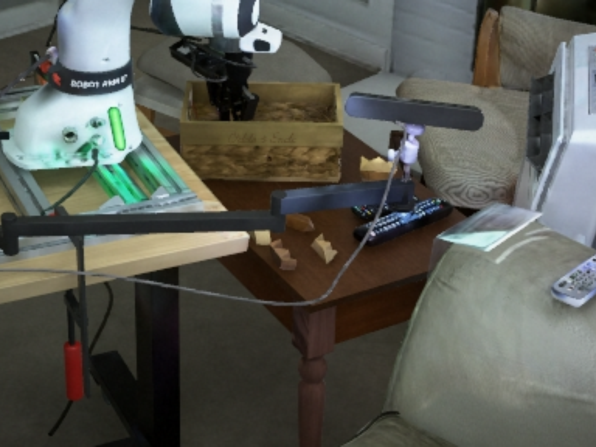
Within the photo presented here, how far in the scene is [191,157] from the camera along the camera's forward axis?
8.002ft

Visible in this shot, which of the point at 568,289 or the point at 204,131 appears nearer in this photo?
the point at 568,289

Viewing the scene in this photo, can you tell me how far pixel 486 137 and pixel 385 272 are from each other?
2.575 feet

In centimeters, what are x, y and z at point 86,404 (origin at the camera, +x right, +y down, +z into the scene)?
(-44.5, 38.0, 279.6)

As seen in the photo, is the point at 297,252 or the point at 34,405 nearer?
the point at 297,252

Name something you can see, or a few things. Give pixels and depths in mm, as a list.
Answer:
- paper (495, 230): 2069 mm

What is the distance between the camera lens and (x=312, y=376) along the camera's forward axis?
7.240ft

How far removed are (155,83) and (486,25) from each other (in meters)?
0.848

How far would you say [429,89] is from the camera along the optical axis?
10.137 ft

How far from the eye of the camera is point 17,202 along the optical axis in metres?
2.010

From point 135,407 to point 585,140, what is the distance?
104.1cm

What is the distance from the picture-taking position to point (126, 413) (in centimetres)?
258.5

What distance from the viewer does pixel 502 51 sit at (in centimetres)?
315.5

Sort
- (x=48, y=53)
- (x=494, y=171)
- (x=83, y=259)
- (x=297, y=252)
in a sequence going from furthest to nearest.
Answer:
(x=494, y=171) → (x=297, y=252) → (x=48, y=53) → (x=83, y=259)

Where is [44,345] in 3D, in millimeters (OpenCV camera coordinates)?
(-567, 272, 2977)

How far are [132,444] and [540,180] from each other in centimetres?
92.3

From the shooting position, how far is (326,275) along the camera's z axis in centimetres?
218.6

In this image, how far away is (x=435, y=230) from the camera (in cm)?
232.4
